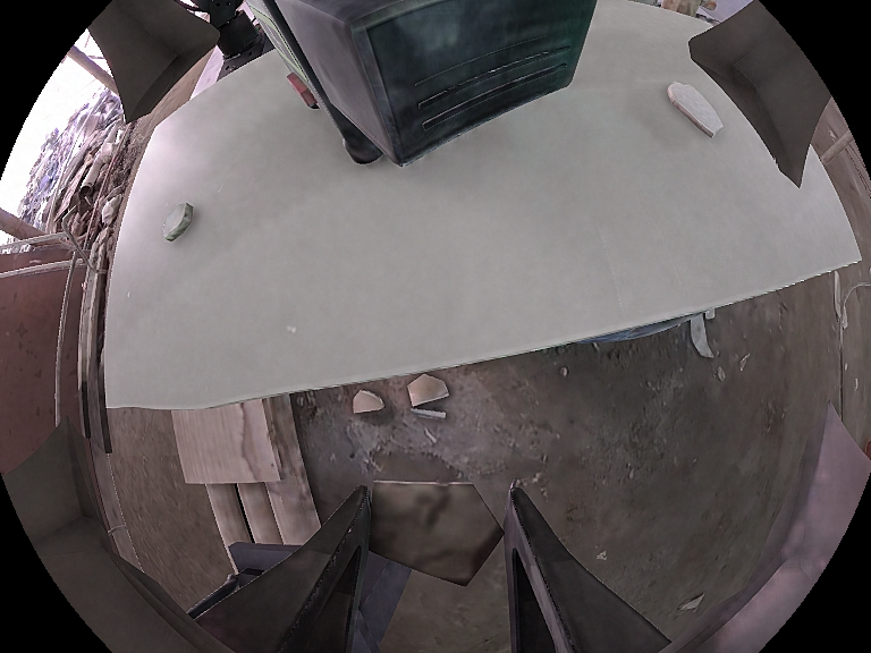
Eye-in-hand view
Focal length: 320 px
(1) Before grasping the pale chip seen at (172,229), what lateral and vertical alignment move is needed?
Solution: left by 16.2 centimetres, then up by 8.8 centimetres
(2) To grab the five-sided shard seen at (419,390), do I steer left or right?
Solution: left
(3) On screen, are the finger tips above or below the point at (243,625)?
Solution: above
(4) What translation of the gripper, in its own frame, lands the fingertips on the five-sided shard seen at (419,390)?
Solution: left by 4.4 centimetres, then down by 18.7 centimetres, then forward by 33.5 centimetres
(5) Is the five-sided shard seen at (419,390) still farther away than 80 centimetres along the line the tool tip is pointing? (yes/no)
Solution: no
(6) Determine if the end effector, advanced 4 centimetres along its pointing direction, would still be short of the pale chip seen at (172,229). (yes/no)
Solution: yes
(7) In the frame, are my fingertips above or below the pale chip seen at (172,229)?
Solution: below
